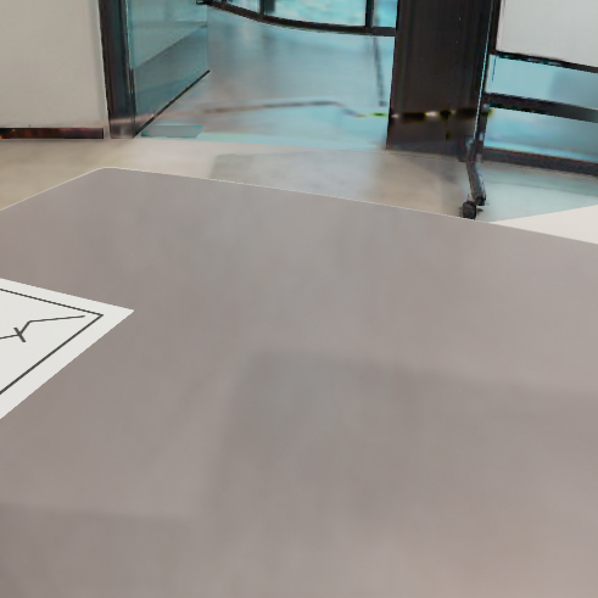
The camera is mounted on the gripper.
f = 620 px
> Distance from the laptop at (x=378, y=512) to the surface at (x=235, y=409)?
3.8 cm.
> How long would a straight line from the surface at (x=393, y=446) to the surface at (x=284, y=576) be?
3.9 cm.
> Find the depth of the surface at (x=393, y=446).
11.7 cm.
> How far is it from the surface at (x=355, y=535) over to the surface at (x=562, y=288)?
13.6 cm.
